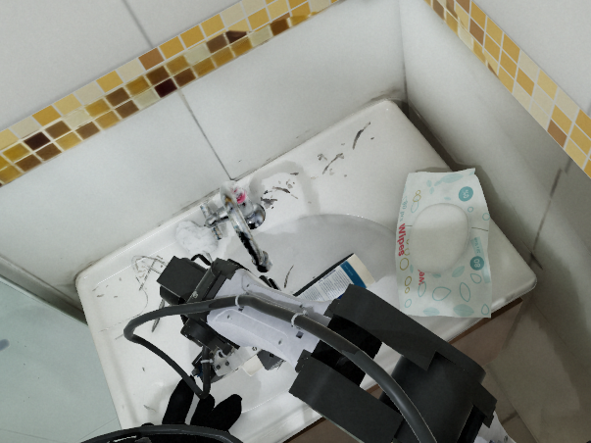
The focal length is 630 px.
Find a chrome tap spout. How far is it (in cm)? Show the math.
Pixel: (230, 194)
Opposite edges: (226, 181), (263, 272)
Apparent span = √((263 − 226)² + (272 − 181)²) = 98 px
True span ≈ 11.6 cm
Distance = focal length × true span ÷ apparent span = 630 × 11.6 ÷ 98 = 74.6 cm
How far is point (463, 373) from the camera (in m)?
0.453
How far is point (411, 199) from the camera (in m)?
0.870
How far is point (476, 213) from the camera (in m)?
0.808
